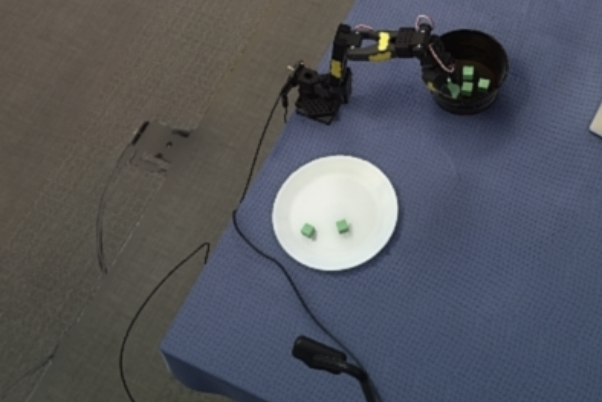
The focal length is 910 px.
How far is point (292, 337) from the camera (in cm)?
168.7
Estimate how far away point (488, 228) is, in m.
1.75
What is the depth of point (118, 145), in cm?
278.1
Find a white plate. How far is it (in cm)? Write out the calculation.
Position in the image: (368, 216)
Opposite edges: (271, 213), (396, 213)
Size in the image = 396 - 271 = 125 px
True size ≈ 24.7 cm
Depth = focal length × true size / size in the image = 910 × 24.7 / 125 = 179.8 cm
